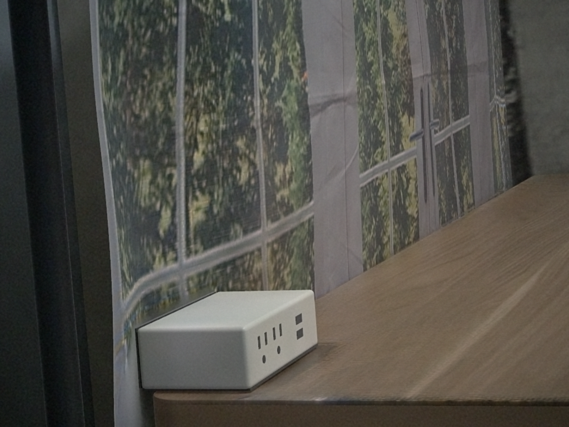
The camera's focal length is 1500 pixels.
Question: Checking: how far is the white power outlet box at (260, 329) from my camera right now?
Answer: approximately 94 cm

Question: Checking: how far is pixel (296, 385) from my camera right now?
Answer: approximately 94 cm

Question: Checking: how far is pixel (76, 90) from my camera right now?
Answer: approximately 248 cm

